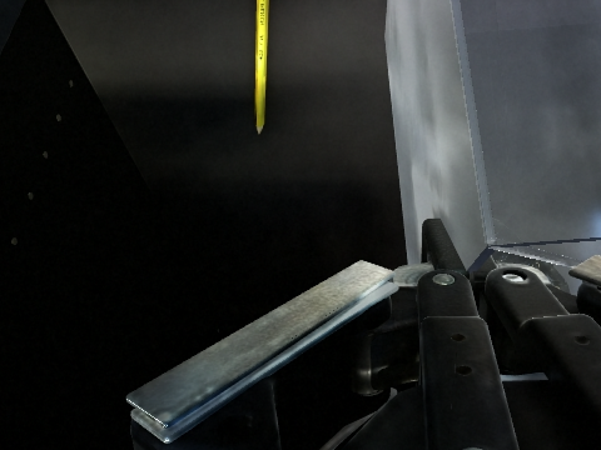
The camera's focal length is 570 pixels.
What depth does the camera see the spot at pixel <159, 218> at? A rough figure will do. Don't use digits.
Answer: Fifty-seven centimetres.
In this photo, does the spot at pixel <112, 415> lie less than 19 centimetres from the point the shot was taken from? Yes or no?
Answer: No.
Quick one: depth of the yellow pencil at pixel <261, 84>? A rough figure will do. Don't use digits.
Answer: Forty-one centimetres.
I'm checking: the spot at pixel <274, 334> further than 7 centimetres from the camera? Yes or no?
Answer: Yes.
